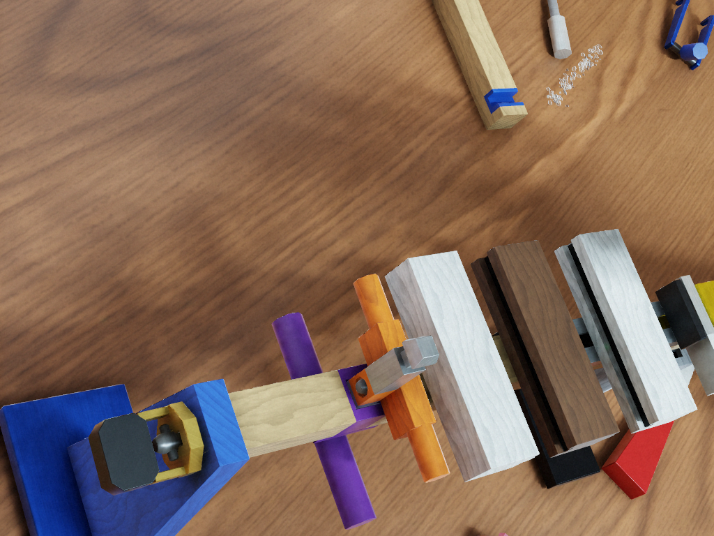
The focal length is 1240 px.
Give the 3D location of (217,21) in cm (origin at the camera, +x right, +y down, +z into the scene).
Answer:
(-8.7, -15.3, 77.3)

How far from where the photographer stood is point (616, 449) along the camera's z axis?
793mm

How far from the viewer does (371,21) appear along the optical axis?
849mm

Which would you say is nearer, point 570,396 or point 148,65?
point 570,396

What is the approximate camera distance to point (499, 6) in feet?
3.05

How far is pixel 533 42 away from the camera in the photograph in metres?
0.93

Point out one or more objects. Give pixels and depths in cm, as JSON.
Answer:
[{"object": "wedge", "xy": [634, 450], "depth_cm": 78.5}, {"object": "black yellow block", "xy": [133, 447], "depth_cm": 47.4}, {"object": "grooved block", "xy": [627, 305], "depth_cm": 61.9}, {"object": "white rectangular bar", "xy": [471, 352], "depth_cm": 55.1}, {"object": "post", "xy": [360, 505], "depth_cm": 54.6}]

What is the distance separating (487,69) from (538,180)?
85 mm

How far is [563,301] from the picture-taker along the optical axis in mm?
596

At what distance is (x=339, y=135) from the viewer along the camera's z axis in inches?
30.99

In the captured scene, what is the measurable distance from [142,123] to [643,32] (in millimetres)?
485

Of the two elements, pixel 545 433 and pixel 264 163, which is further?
pixel 264 163

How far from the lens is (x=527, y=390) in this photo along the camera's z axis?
0.58 metres

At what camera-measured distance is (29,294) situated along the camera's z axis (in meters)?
0.63

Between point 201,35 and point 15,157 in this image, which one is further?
point 201,35

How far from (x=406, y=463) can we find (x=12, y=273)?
24.2cm

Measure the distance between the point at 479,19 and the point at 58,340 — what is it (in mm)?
406

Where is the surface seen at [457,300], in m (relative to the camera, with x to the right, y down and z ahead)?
(0.045, 0.015, 0.560)
